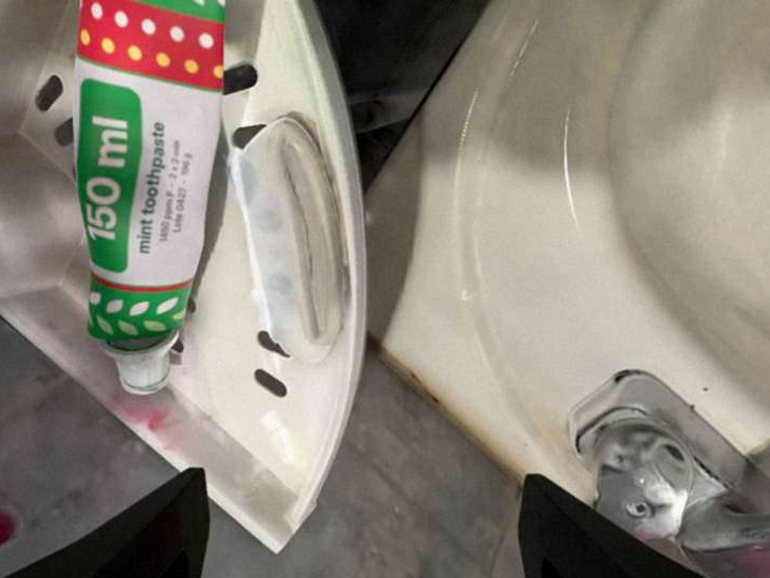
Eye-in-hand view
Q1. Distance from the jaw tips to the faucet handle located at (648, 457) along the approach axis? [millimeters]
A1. 143 millimeters

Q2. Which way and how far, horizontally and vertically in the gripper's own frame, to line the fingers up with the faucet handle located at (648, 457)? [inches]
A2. Right: 5.1 inches; down: 3.8 inches

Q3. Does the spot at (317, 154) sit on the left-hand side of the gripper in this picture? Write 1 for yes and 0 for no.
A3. 1

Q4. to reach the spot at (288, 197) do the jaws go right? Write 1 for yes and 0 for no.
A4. 0

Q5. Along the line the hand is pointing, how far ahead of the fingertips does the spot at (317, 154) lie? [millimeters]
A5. 106 millimeters

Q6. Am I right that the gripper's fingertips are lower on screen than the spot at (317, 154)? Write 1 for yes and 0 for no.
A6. 1

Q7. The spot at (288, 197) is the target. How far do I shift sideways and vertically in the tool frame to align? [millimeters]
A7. Left: 25 millimeters; up: 30 millimeters

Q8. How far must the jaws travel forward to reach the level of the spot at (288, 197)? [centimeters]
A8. 10.8 centimeters

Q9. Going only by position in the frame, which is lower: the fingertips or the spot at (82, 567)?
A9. The spot at (82, 567)

